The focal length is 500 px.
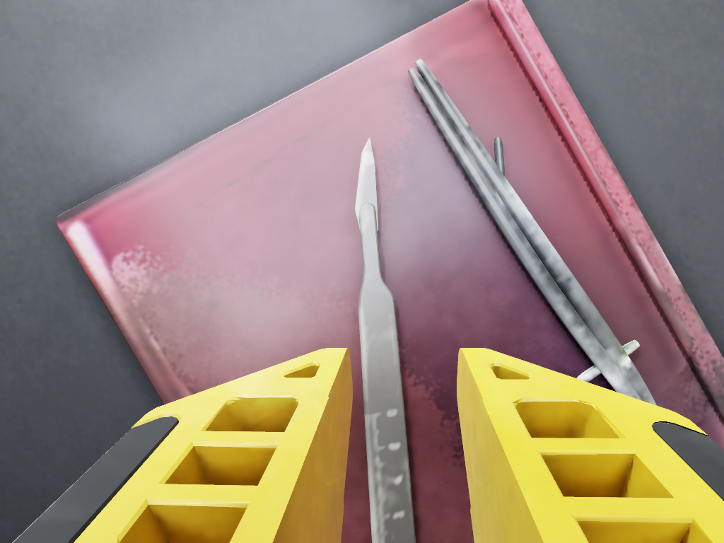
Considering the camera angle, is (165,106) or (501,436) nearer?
(501,436)

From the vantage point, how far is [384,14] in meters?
0.150

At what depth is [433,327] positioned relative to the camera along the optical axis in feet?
0.470

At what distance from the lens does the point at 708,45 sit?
155mm

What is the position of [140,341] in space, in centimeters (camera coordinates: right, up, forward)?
(-6.2, -2.0, 14.0)

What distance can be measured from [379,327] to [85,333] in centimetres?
8.8

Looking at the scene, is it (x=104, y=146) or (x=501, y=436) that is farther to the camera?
(x=104, y=146)

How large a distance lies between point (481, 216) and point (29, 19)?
0.144 m

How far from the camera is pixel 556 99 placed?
139 mm

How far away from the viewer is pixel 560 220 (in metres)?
0.144

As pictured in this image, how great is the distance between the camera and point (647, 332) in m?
0.146

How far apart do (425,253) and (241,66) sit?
0.257 ft

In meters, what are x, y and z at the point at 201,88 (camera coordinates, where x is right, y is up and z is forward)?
(-0.048, 0.055, 0.148)

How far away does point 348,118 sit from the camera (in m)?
0.141

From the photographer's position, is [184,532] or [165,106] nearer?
[184,532]

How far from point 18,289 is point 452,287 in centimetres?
12.8

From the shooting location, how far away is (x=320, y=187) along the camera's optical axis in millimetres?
141
